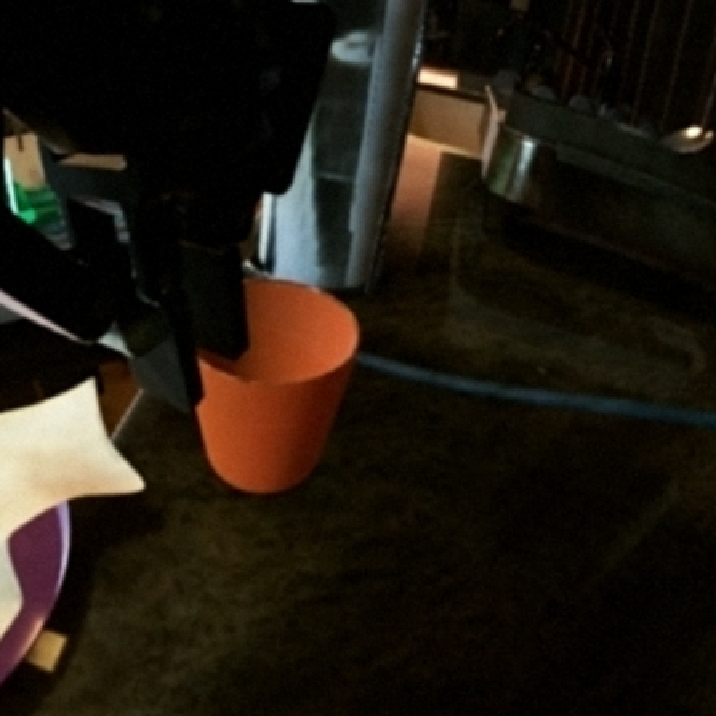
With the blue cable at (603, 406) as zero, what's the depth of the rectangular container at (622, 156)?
The rectangular container at (622, 156) is farther by 19.2 cm.
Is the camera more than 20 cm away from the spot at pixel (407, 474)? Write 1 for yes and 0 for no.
1
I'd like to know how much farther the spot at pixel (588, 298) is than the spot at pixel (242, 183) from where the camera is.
I'd say 36.0 cm.
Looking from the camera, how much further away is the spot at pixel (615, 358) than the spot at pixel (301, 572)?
Depth difference is 18.6 cm.
